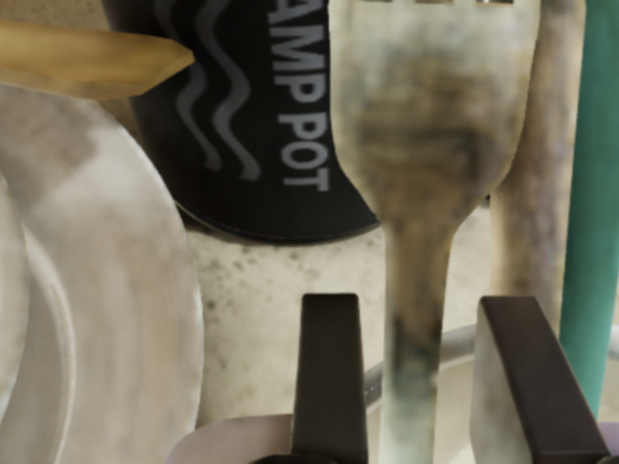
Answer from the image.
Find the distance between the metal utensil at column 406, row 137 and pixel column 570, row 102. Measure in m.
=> Roughly 0.022m.
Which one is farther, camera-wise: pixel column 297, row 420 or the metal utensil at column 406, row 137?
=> The metal utensil at column 406, row 137 sits farther back.
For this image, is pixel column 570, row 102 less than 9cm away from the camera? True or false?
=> False.
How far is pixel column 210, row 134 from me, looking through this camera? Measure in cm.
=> It's roughly 23.6cm from the lens.
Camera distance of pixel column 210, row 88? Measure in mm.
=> 220mm, roughly.
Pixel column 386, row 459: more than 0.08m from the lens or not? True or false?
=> True.
